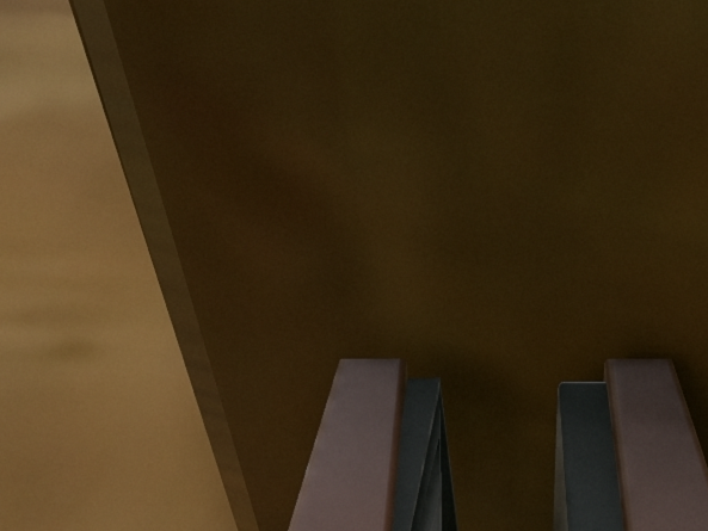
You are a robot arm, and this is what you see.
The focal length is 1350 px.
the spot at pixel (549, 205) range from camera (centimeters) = 8.2
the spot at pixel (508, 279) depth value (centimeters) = 8.9
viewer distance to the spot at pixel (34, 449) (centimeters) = 17.2
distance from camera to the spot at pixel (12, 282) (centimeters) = 19.1
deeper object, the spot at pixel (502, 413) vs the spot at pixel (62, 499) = spot at pixel (62, 499)
